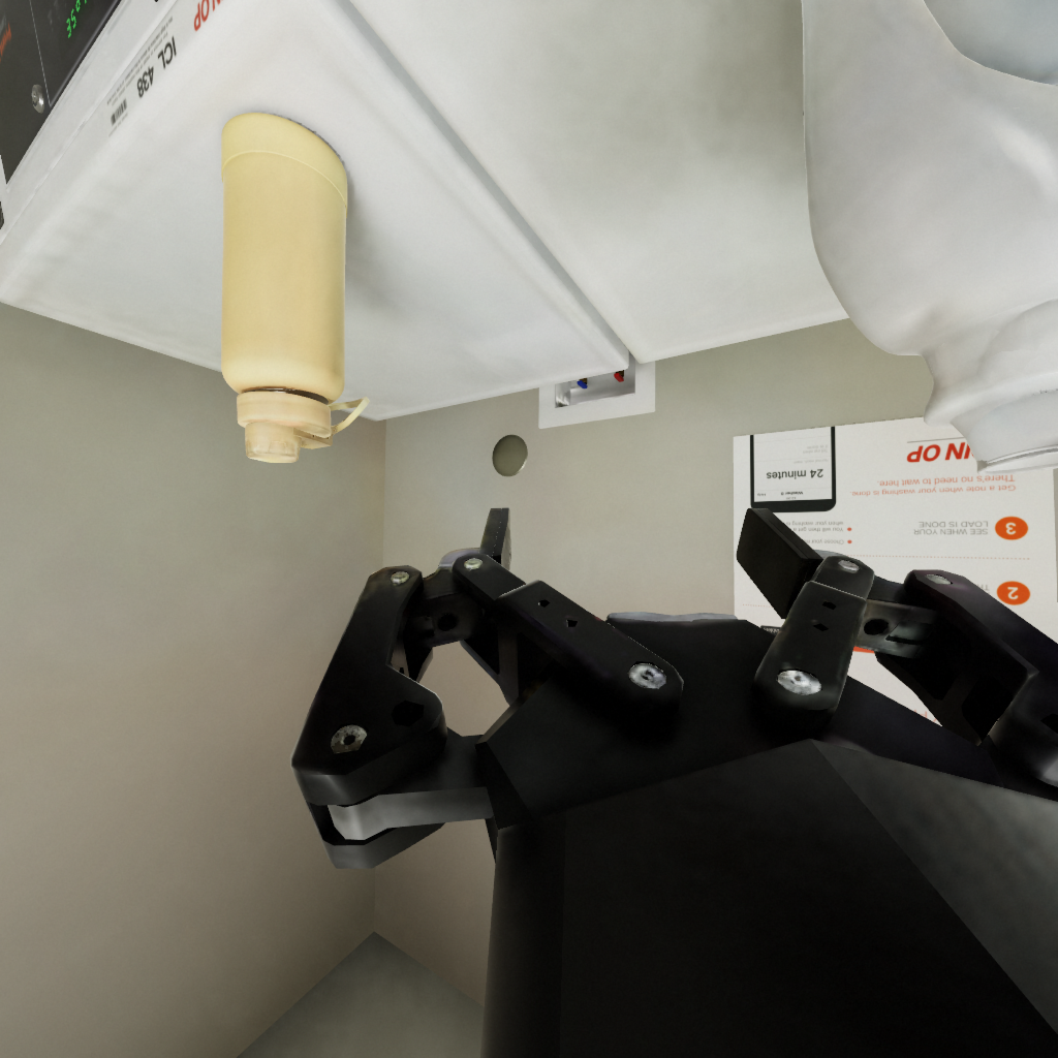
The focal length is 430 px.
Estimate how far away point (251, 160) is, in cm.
32.5
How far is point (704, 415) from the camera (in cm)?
83.9
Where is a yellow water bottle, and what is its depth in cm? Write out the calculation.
Position in the image: (287, 170)
Opposite edges: (284, 117), (284, 392)
Span in pixels = 392 - 117 = 275 px
Physical span ≈ 20.9 cm
Depth = focal length * physical span / span in pixels = 430 * 20.9 / 275 = 32.7 cm
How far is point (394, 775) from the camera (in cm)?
6.9
